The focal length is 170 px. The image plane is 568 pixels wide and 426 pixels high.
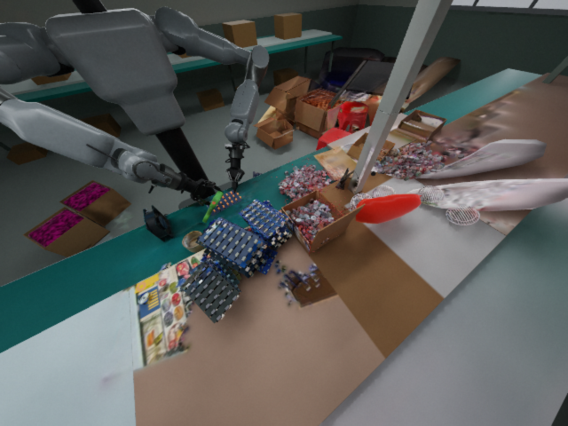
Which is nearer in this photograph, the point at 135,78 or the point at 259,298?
the point at 259,298

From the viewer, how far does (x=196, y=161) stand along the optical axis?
1.057 m

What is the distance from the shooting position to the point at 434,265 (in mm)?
622

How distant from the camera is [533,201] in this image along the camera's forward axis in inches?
25.81

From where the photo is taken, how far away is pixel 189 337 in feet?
1.720

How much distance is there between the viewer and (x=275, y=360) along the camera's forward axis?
48.4 centimetres

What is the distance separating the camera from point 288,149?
7.829ft

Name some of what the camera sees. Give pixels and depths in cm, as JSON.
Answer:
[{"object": "blue board panel", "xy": [264, 210], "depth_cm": 65.5}]

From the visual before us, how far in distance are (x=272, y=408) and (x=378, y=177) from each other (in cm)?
100.1

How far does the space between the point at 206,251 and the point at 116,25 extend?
802 millimetres

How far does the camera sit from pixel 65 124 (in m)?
0.410

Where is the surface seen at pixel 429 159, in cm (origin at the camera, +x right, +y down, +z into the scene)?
(76.9, -28.3, 88.5)

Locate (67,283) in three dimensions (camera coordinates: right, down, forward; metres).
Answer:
(-0.854, 0.279, 0.664)

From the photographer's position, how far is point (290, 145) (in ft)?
7.990

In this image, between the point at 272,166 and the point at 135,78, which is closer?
the point at 135,78

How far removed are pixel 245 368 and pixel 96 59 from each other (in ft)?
3.643

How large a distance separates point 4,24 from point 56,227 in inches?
64.77

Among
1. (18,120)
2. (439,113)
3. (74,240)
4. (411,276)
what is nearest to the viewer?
(18,120)
